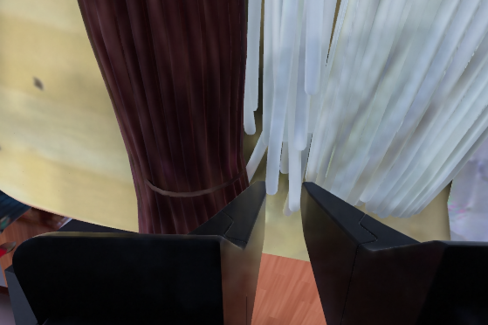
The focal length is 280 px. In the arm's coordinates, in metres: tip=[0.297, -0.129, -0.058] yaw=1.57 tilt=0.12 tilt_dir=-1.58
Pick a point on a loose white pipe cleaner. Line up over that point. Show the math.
Loose white pipe cleaner: pixel (279, 113)
Where the gripper would land: (287, 158)
Offset right in the image ≈ -0.004 m
Offset up in the image ≈ 0.028 m
Image right, in the arm's axes = (cos(yaw), sin(yaw)) = (cos(1.57), sin(1.57)) = (0.001, 1.000)
Image up, in the arm's axes = (-sin(yaw), cos(yaw)) = (-1.000, 0.001)
Move = offset right × image right + offset up × image up = -0.004 × (0.001, 1.000) + 0.028 × (-1.000, 0.001) = (-0.028, -0.004) m
Target = tip + move = (0.297, -0.129) + (-0.028, -0.004) = (0.269, -0.133) m
Distance to move = √((-0.028)² + (-0.004)²) = 0.028 m
Already lined up (within 0.02 m)? 0.028 ≥ 0.02, so no
